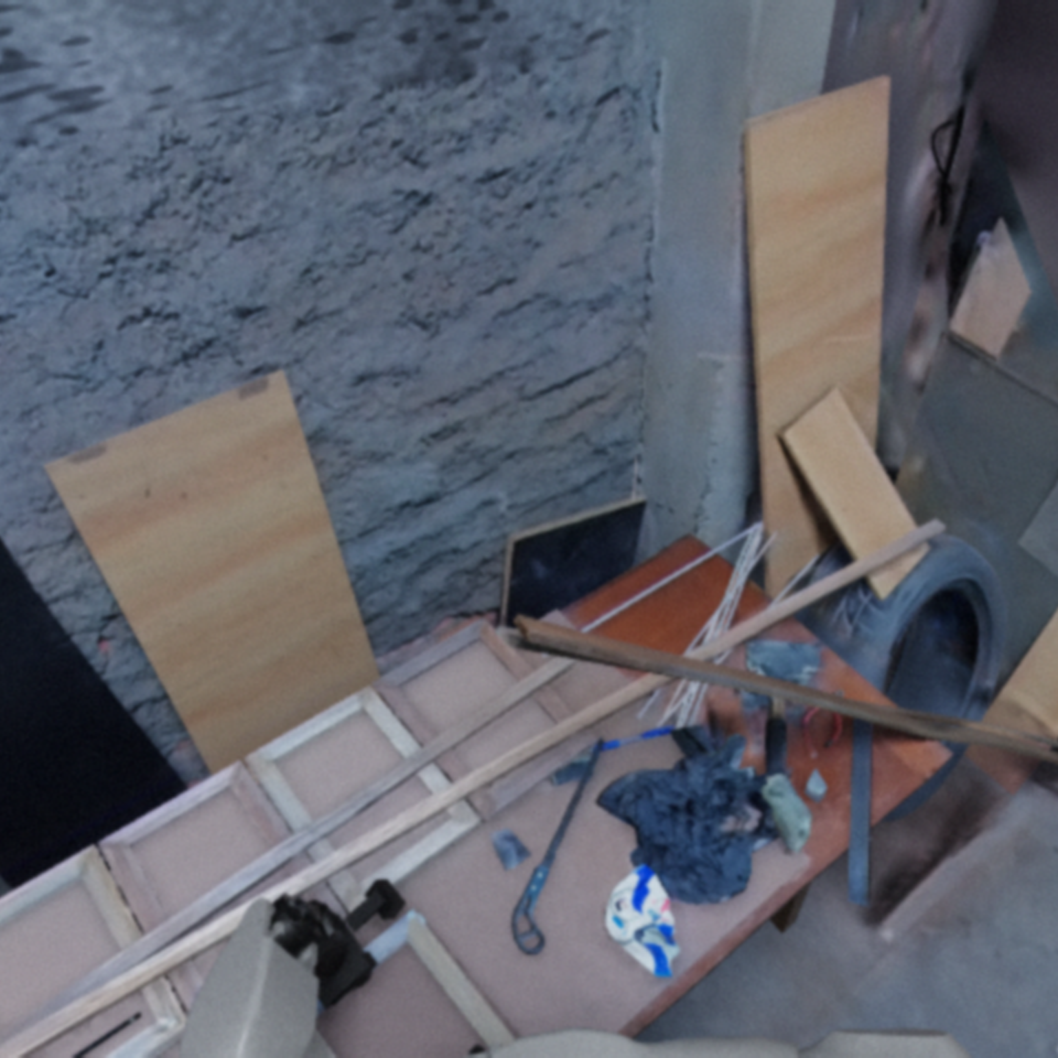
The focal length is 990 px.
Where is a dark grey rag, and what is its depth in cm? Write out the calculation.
Pixel: (708, 805)
Edge pixels: (631, 863), (793, 768)
Size in the image = √((793 − 631)² + (863 − 768)²) = 188 px
True size ≈ 28.1 cm
Distance from the camera = focal length × true size ÷ size in the image = 990 × 28.1 ÷ 188 = 148.0 cm
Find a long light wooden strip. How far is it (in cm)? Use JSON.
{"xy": [305, 882], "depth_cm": 131.5}
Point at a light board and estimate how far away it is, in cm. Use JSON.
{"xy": [858, 519], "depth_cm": 185.9}
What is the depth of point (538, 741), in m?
1.492
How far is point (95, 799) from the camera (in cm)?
156.1
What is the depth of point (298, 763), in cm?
146.5
